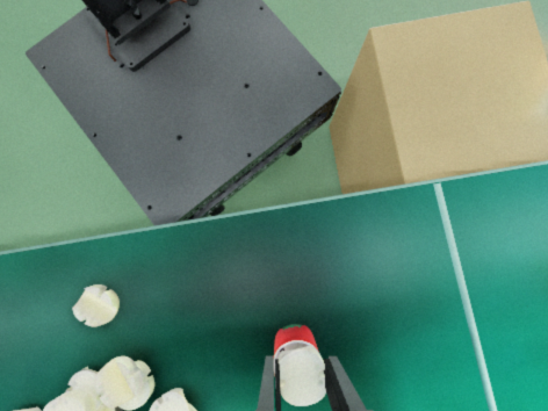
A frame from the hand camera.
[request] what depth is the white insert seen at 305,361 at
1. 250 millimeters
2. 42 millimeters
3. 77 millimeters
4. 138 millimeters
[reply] 4.
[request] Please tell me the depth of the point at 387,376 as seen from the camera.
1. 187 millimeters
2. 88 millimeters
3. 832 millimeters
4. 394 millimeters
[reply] 1.
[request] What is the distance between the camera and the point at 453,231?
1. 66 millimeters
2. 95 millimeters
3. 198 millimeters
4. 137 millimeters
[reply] 3.
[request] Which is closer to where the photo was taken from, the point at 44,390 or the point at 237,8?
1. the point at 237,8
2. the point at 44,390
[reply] 2.
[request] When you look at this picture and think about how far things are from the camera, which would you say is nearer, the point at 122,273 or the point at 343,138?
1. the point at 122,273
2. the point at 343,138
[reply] 1.
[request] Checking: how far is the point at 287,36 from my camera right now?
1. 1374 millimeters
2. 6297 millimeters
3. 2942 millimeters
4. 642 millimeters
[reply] 4.
